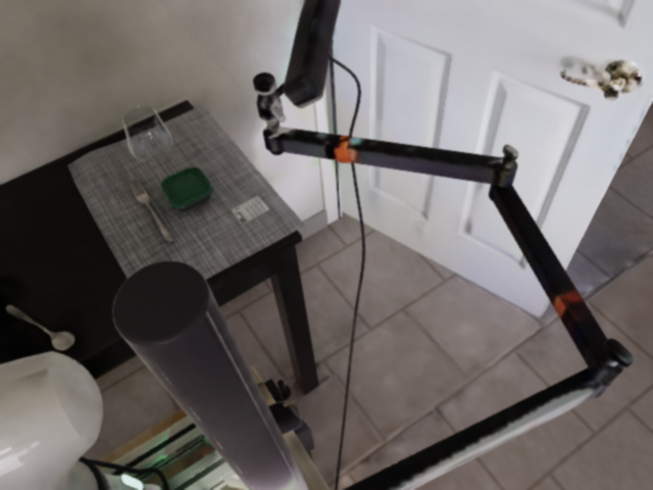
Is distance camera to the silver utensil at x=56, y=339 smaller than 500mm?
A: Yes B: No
B
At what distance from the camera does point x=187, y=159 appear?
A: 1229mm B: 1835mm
A
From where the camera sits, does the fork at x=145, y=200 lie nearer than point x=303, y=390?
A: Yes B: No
A
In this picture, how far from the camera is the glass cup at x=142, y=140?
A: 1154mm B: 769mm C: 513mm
A
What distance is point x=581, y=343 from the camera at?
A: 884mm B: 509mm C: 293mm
B
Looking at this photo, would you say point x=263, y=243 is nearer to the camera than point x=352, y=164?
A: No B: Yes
A
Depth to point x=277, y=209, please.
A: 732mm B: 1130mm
B
